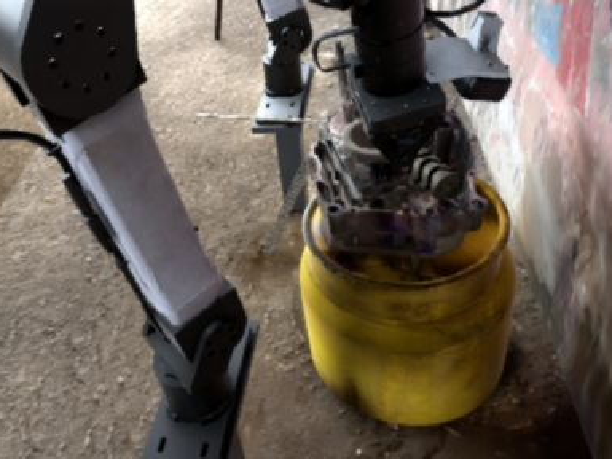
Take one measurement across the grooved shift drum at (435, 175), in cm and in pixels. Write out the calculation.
Actual span ≈ 3.6 cm
Edges: (424, 188), (446, 164)
Span in the image = sqrt((446 - 424)^2 + (188 - 164)^2) = 33 px
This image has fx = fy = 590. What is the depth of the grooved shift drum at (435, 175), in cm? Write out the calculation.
Distance = focal length * actual span / span in the image = 590 * 3.6 / 33 = 64.4 cm
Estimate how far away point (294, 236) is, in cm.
109.7
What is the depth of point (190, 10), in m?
2.065
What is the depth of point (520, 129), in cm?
92.4
